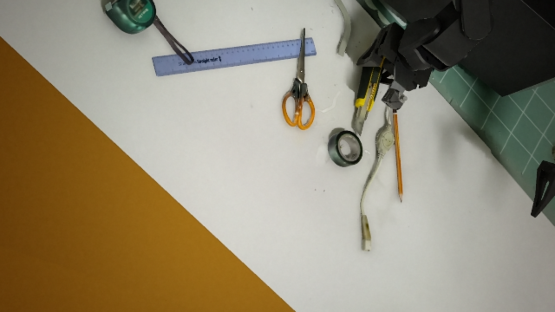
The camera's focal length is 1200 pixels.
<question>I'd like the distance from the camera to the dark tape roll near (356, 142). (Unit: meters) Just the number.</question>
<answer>1.94</answer>
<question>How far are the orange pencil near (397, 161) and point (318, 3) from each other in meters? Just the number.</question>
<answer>0.30</answer>
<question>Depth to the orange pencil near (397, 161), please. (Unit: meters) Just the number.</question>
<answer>2.00</answer>
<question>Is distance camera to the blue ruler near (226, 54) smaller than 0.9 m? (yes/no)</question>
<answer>no</answer>
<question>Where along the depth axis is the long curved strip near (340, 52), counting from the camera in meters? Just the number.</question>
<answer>1.98</answer>
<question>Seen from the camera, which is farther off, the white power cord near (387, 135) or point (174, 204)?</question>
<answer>white power cord near (387, 135)</answer>
